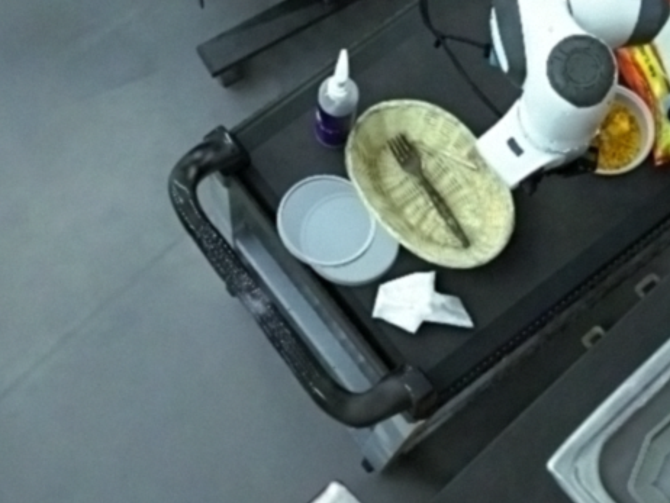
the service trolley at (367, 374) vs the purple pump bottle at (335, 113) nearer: the purple pump bottle
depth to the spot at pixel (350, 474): 8.8 feet
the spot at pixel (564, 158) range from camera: 5.4 feet
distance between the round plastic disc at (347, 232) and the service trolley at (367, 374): 1.2 feet
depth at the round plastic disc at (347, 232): 6.2 feet
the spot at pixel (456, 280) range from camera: 6.3 feet
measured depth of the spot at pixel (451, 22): 6.5 feet
